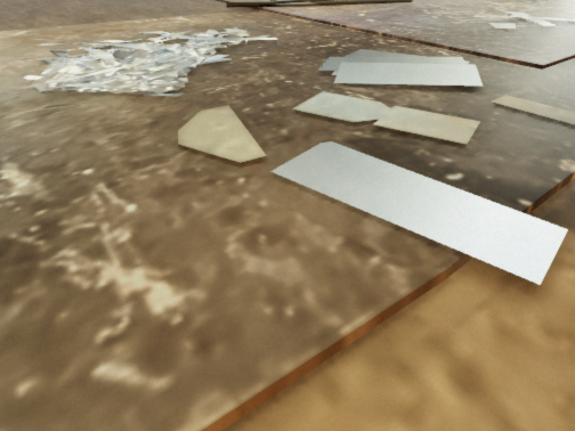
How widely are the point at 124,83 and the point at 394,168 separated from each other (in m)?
0.261

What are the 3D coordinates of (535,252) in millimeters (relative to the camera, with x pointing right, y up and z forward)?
(97, -14, 153)

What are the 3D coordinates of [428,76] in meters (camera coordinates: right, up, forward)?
(0.122, 0.120, 0.334)

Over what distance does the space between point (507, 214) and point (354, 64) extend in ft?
0.788

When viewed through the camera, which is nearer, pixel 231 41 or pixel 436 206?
pixel 436 206

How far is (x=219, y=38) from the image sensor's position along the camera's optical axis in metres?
0.472

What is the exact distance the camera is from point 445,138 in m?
0.240

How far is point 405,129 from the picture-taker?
0.828 ft

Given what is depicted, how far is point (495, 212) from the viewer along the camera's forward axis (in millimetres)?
175

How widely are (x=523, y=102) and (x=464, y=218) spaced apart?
17.7cm

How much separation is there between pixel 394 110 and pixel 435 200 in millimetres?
120

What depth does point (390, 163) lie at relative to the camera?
8.47 inches

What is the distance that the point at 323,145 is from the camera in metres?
0.236

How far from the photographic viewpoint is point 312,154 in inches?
8.92

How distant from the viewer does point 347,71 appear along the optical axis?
35.4 centimetres

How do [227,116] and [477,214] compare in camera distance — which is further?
[227,116]
